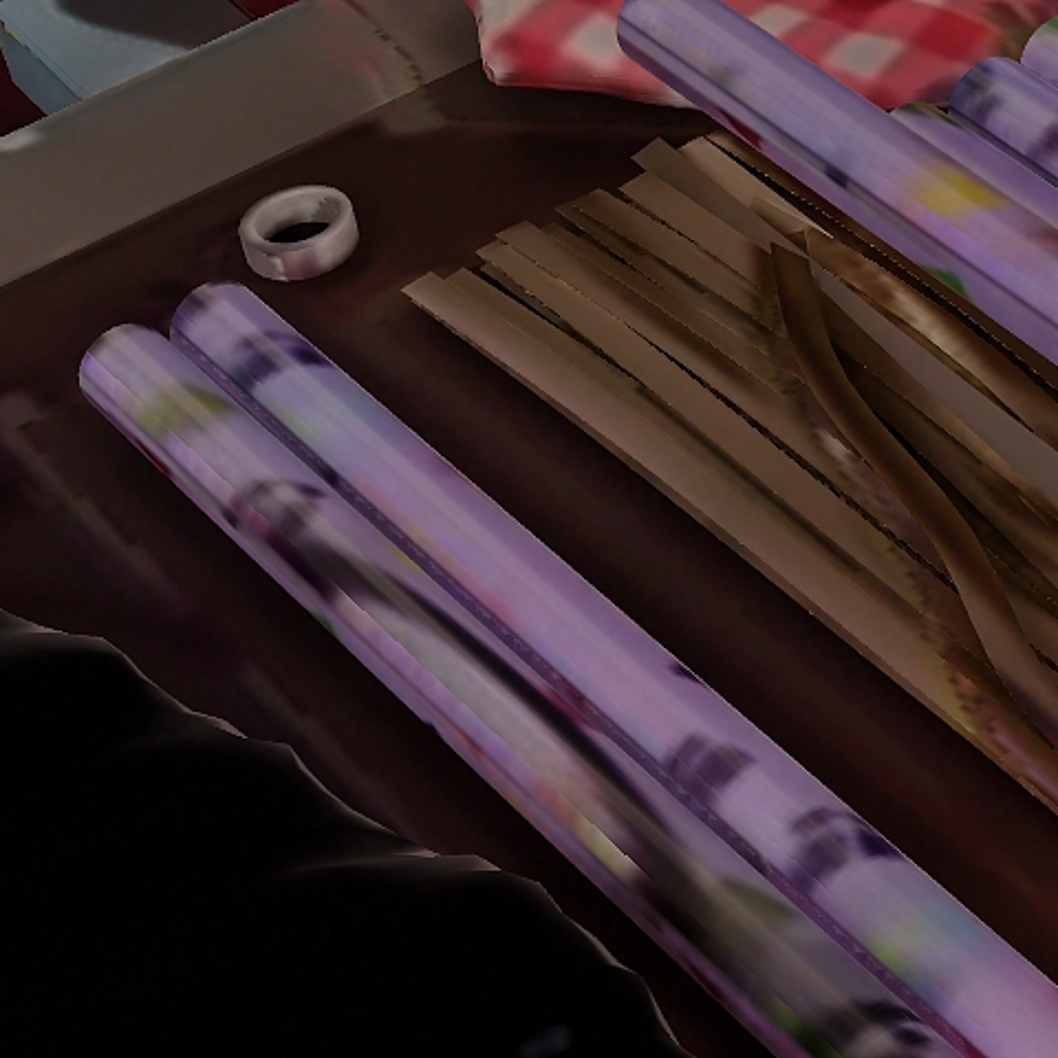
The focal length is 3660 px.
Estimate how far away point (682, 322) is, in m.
1.032
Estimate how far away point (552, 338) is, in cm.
103.9
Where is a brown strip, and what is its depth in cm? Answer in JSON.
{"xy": [671, 166], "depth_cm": 108.4}
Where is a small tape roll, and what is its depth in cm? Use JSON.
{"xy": [270, 219], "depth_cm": 110.8}
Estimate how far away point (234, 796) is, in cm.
85.0
